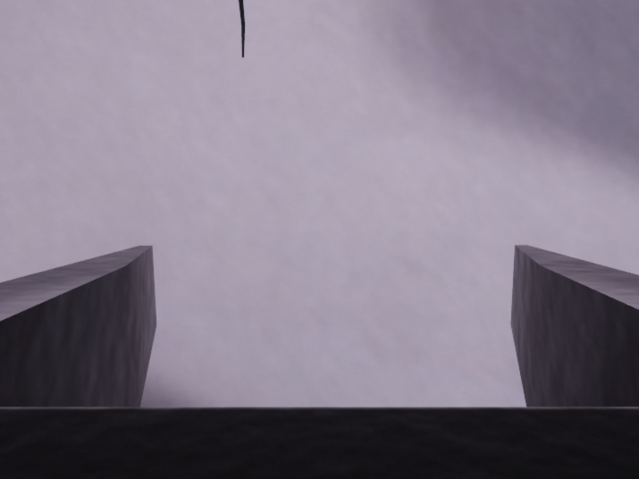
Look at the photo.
(1) Measure the gap from the fingertips to the spot at (442, 249). Measure in mm.
Solution: Around 125 mm, I'd say.
(2) How far must the end effector move forward until its tips are level with the spot at (609, 241), in mm?
Solution: 119 mm along the approach axis.
(3) What distance lies between the spot at (263, 286) and the tips of the gripper, in mm?
Solution: It's 121 mm.
(4) If the gripper were to line up with the spot at (609, 241), would it shift left or right?
Solution: Right, judging by the image.
